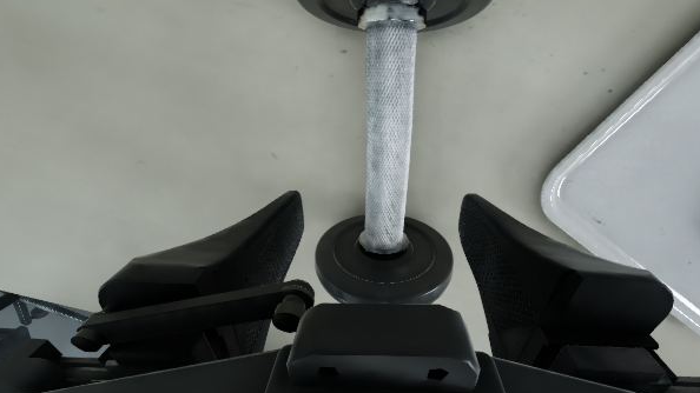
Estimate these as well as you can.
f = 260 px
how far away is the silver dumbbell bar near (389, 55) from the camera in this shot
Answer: 11.9 cm.
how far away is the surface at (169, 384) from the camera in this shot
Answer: 4.5 cm.
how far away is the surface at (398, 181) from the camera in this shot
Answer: 14.6 cm.
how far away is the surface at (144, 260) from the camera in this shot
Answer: 6.7 cm.
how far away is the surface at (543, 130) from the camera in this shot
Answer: 17.4 cm.
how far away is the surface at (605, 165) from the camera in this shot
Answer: 17.4 cm.
